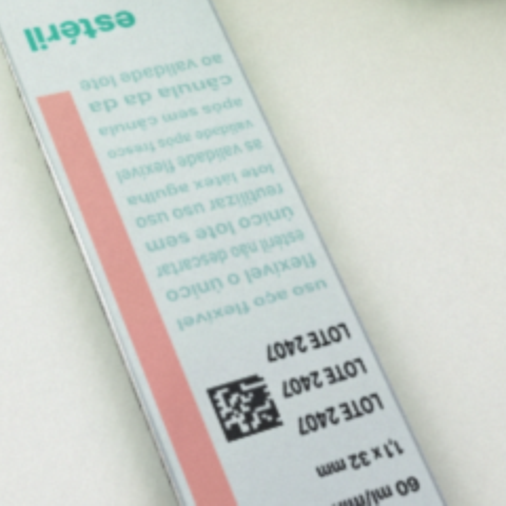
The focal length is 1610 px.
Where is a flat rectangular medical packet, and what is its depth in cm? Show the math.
Position in the image: (180, 121)
Endpoints: (99, 303), (307, 205)
Size in the image = sqrt((307 - 99)**2 + (303 - 205)**2) = 230 px
Real size ~ 3.7 cm
Depth = focal length * real size / size in the image = 1610 * 3.7 / 230 = 25.9 cm
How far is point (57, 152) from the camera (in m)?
0.251
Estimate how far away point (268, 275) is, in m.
0.249
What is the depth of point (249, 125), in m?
0.264
